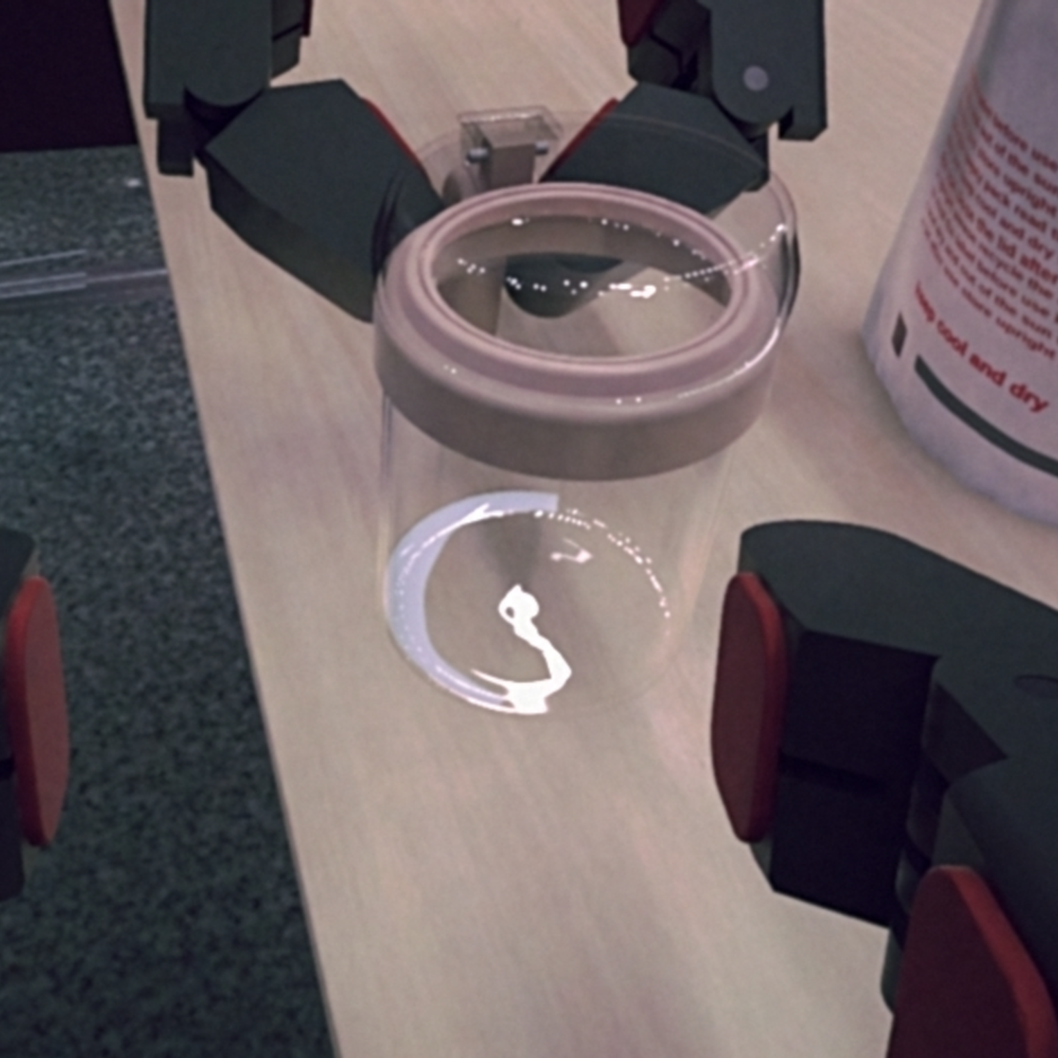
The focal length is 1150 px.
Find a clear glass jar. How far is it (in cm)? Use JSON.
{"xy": [530, 511], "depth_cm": 21.4}
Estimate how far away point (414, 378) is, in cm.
20.9
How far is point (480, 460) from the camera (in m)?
0.208
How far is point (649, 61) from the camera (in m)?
0.296
